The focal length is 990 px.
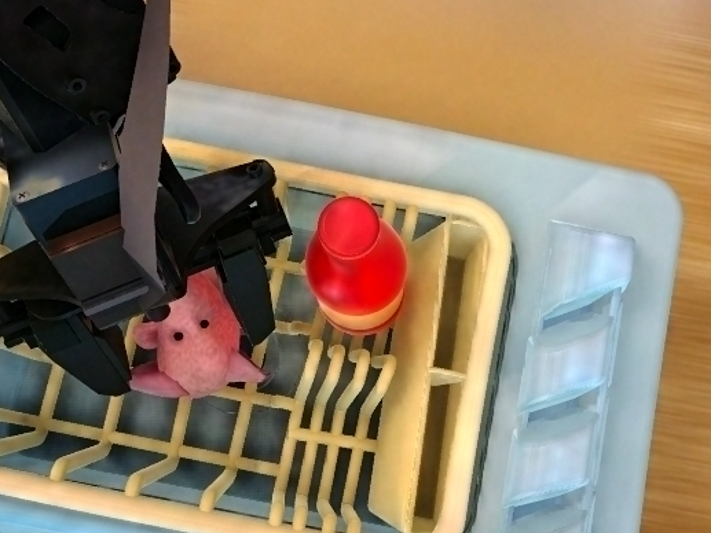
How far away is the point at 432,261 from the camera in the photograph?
13.95 inches

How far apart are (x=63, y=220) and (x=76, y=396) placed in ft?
0.507

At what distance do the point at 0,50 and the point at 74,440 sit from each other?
0.201 m

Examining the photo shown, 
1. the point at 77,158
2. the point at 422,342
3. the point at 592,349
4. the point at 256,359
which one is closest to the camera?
the point at 77,158

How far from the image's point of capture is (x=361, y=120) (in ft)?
1.193

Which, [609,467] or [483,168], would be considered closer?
[609,467]

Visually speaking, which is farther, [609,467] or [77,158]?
[609,467]

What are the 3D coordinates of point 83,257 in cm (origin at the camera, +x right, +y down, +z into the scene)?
(-7.1, -0.2, 25.9)

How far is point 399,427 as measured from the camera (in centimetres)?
35.2

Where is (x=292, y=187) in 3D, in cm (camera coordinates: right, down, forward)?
(-2.3, -2.9, 36.2)

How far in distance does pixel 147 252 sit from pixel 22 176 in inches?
1.53

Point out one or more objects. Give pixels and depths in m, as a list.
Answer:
- yellow dish rack (429, 510): 0.369 m

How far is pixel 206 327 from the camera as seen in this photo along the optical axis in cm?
36.4

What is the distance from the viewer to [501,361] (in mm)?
347

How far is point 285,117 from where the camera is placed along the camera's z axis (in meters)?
0.363

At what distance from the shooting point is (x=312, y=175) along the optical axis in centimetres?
34.8

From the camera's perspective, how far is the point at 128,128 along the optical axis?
0.247m

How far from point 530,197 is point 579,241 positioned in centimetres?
3.0
